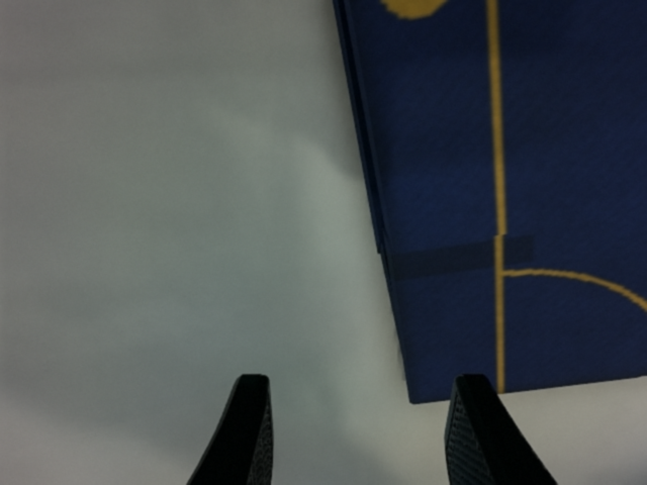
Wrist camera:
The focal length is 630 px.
So how far away from us is the spot at pixel (x=135, y=399) in this picture? Reply in plain English. Answer: 0.225 m from the camera.
Who's farther from the camera here, the spot at pixel (x=230, y=480) or the spot at pixel (x=210, y=337)? Reply in plain English. Answer: The spot at pixel (x=210, y=337) sits farther back.
Give me the range from the camera to the spot at pixel (x=325, y=426). Reply in plain English. Answer: About 0.236 m.
The spot at pixel (x=18, y=213) is how far from the spot at pixel (x=335, y=341)? Reply in plain English. Answer: Somewhere around 0.103 m.
